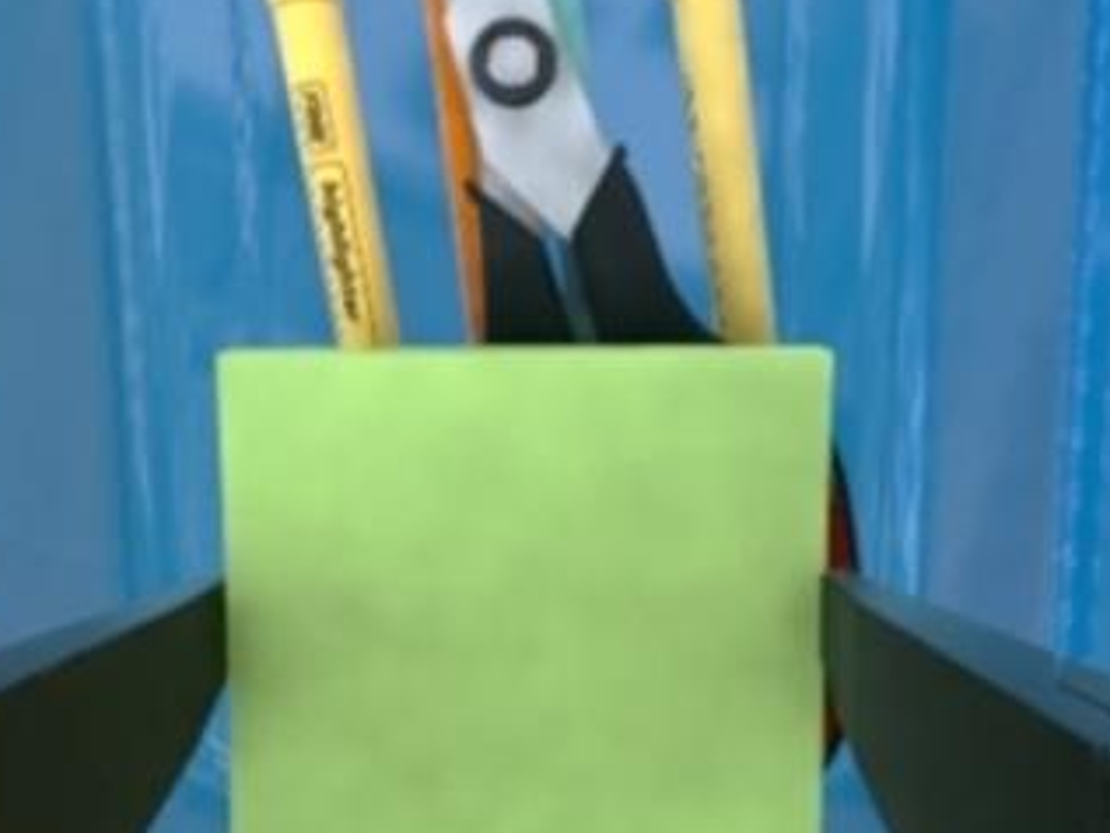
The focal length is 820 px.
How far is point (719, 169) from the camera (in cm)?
12.2
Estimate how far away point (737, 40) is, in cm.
12.0
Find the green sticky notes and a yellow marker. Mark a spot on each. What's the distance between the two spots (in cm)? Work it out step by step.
Green sticky notes: pixel (435, 757), depth ~ 10.4 cm
Yellow marker: pixel (348, 190), depth ~ 12.1 cm
Gap across the image ~ 7.7 cm
Depth gap = 12.1 - 10.4 = 1.7 cm
Distance = sqrt(gap across the image**2 + depth gap**2) = sqrt(7.7**2 + 1.7**2) = 7.9 cm
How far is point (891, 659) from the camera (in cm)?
8.3
